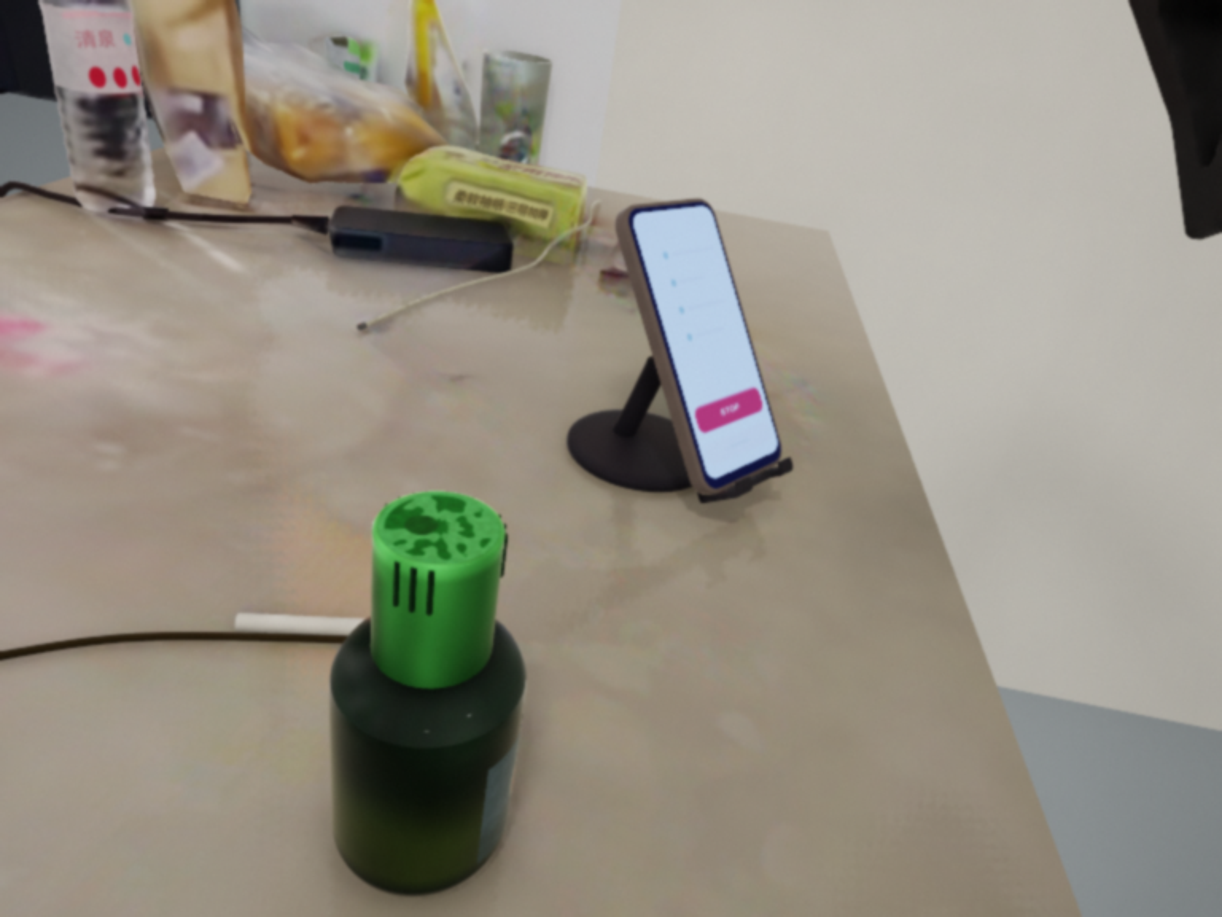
- Looking at the green cap near (433, 626), how wide is it? (in m)
= 0.035
- Please estimate the real-world length of the green cap near (433, 626), taking its longest visible dimension. (in m)
= 0.057
- From where this photo was taken, how far away is the phone near (719, 381)? (in m)
= 0.490
